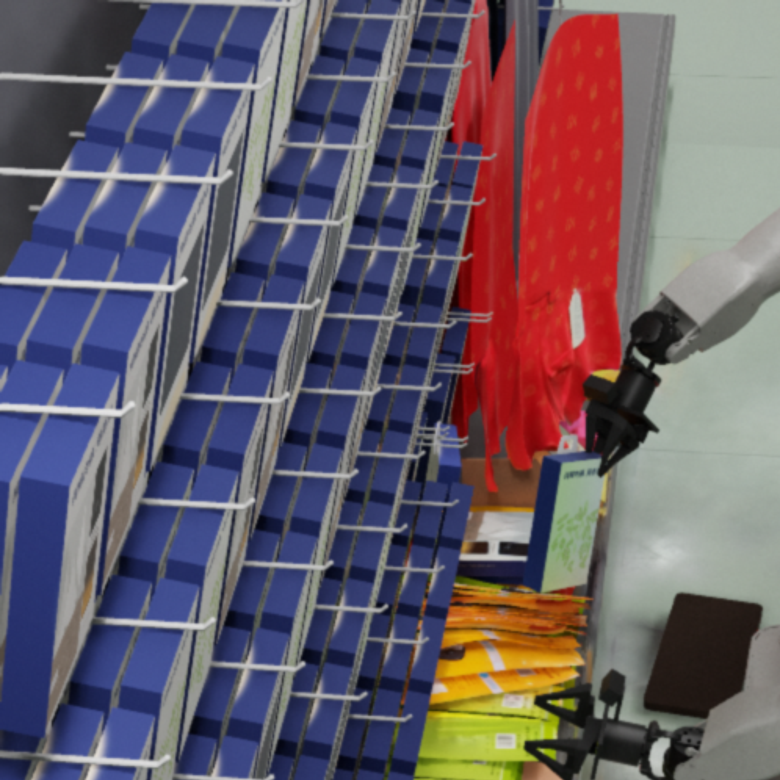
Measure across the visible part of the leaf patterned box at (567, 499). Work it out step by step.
Physical size ~ 21.6 cm
Edge pixels: (553, 590), (577, 441)
Size in pixels = sqrt((577 - 553)**2 + (590 - 441)**2) = 151 px
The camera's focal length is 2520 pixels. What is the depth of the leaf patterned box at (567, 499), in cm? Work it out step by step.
Depth = focal length * physical size / size in pixels = 2520 * 21.6 / 151 = 360.5 cm
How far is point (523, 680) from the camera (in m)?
3.638
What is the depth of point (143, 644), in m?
1.798
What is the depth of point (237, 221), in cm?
205.6
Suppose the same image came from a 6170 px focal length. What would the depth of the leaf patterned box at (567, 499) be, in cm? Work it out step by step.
Depth = focal length * physical size / size in pixels = 6170 * 21.6 / 151 = 882.6 cm
